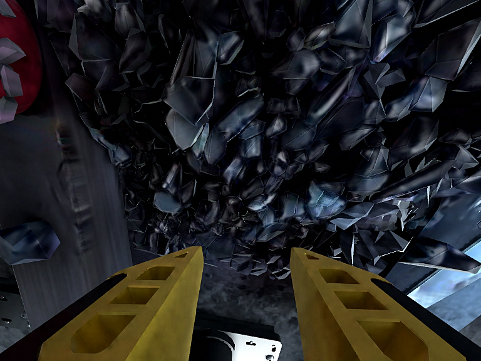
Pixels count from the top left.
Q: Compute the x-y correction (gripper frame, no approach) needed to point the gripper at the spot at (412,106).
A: The gripper is lined up with the spot at (412,106) once it moves 11.2 cm right and 7.3 cm up.
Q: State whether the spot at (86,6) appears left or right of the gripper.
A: Horizontally, the spot at (86,6) is offset from the gripper to the left.
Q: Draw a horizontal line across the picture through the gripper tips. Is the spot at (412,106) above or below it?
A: The spot at (412,106) appears above the gripper tips in the picture.
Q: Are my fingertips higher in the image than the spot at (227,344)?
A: Yes.
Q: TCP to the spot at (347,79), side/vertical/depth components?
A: I can touch the spot at (347,79) with my fingertips by moving 6.3 cm right, 8.9 cm up and 5.9 cm forward.
